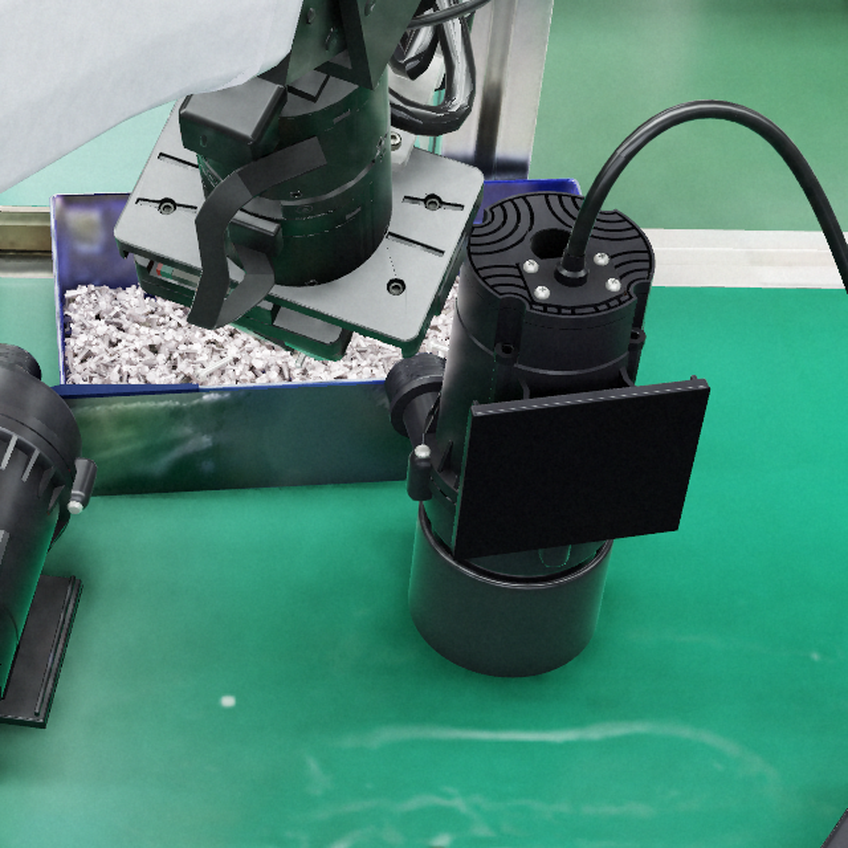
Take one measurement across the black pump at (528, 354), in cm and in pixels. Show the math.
True size ≈ 12.3 cm
Endpoints: (482, 222), (596, 549)
Size in pixels = sqrt((596 - 482)^2 + (549 - 222)^2) = 346 px
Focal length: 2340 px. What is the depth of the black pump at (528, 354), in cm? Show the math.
Distance = focal length * true size / size in pixels = 2340 * 12.3 / 346 = 83.2 cm
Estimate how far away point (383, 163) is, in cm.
67.7
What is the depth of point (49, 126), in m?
0.464
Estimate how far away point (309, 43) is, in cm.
56.2
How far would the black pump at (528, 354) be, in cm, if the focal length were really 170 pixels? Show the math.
Distance = focal length * true size / size in pixels = 170 * 12.3 / 346 = 6.0 cm
